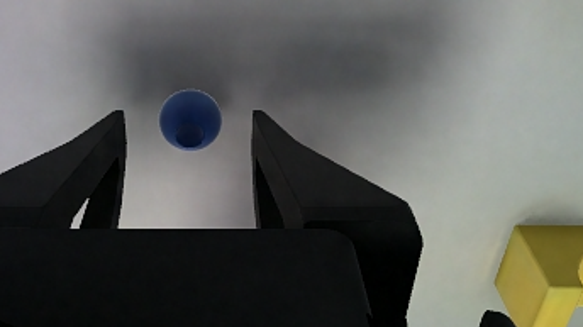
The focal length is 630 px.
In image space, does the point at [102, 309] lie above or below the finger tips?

Below

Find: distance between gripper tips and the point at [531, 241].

About 12.6 centimetres

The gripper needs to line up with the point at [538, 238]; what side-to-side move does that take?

Right: 11.8 centimetres

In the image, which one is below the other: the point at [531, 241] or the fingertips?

The point at [531, 241]

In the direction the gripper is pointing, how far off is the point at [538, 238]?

About 0.7 centimetres

